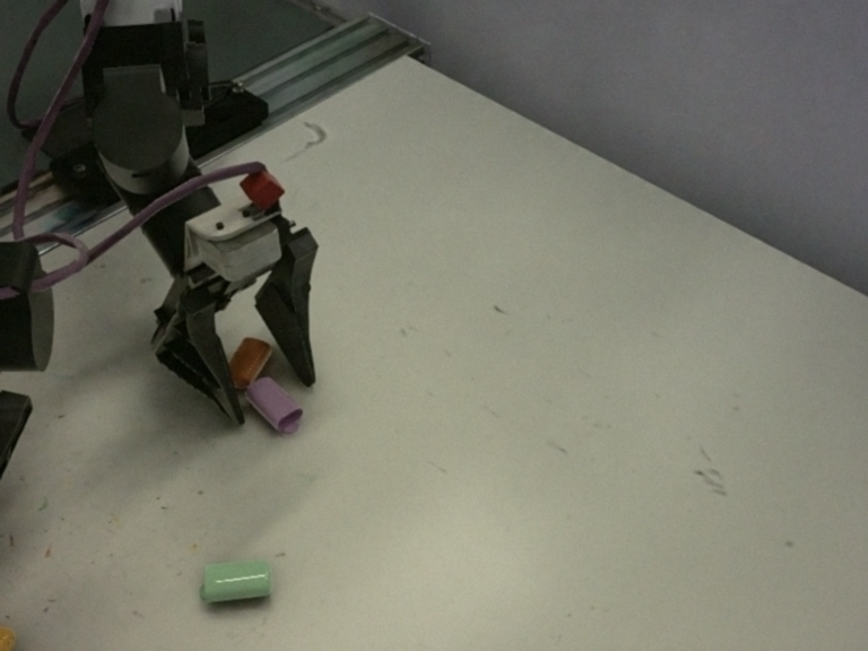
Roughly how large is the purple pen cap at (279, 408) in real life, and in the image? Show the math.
True size ≈ 4.8 cm
Endpoints: (253, 382), (299, 428)
Apparent size = √((299 − 253)² + (428 − 382)²) = 65 px
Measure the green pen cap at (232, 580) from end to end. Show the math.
True size ≈ 4.2 cm
Endpoints: (203, 583), (272, 576)
Apparent size = √((272 − 203)² + (583 − 576)²) = 69 px
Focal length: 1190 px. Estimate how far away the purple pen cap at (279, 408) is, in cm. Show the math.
Depth = focal length × true size ÷ apparent size = 1190 × 4.8 ÷ 65 = 87.9 cm
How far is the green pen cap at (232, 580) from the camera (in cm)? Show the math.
Depth = focal length × true size ÷ apparent size = 1190 × 4.2 ÷ 69 = 72.4 cm
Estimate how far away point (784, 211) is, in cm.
102.0
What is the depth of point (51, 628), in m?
0.73
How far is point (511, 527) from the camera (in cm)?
79.9
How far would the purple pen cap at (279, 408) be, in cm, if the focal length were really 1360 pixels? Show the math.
Depth = focal length × true size ÷ apparent size = 1360 × 4.8 ÷ 65 = 100.4 cm
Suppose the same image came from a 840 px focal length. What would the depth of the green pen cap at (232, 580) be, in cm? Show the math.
Depth = focal length × true size ÷ apparent size = 840 × 4.2 ÷ 69 = 51.1 cm
